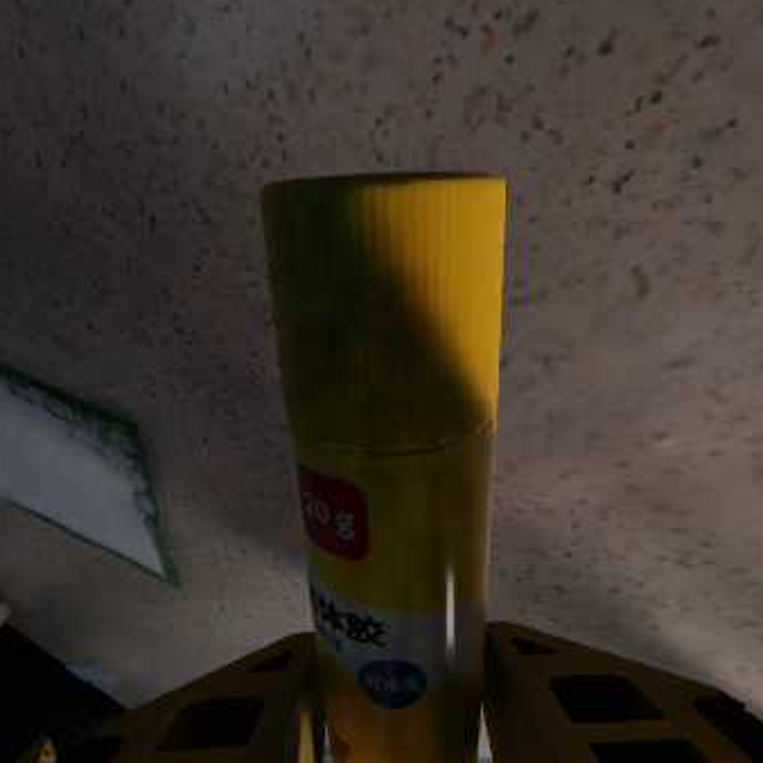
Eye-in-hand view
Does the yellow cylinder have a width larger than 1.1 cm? yes
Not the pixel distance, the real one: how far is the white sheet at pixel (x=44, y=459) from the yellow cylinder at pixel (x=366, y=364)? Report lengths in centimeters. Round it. 35 cm
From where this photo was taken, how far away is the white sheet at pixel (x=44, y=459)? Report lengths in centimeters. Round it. 31 cm
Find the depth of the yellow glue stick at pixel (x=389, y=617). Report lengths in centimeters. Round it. 6 cm
